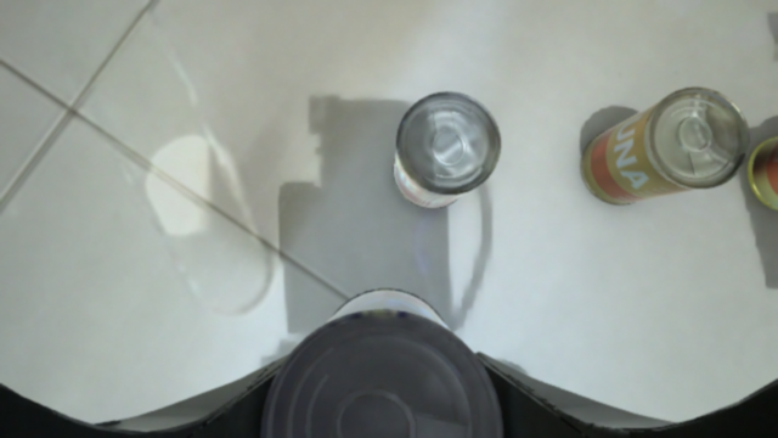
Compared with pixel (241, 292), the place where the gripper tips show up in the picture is lower.
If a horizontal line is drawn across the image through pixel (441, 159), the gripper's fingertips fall below it.
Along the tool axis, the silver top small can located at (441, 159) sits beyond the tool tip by 11.3 cm.
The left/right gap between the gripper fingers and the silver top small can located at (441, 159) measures 2.9 cm to the right.
